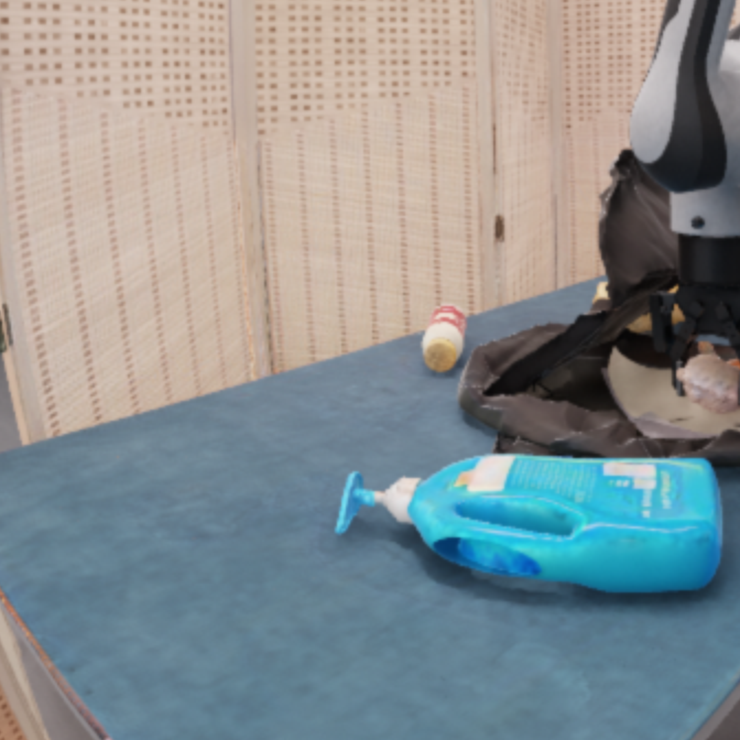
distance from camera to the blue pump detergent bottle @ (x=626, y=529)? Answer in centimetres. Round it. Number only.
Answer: 51
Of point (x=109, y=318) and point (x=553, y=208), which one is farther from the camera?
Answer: point (x=553, y=208)
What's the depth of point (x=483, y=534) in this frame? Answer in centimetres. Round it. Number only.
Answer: 54
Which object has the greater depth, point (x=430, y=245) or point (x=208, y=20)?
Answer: point (x=430, y=245)
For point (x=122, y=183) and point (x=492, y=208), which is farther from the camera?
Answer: point (x=492, y=208)
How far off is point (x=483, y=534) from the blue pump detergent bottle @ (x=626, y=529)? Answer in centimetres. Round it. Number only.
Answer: 10
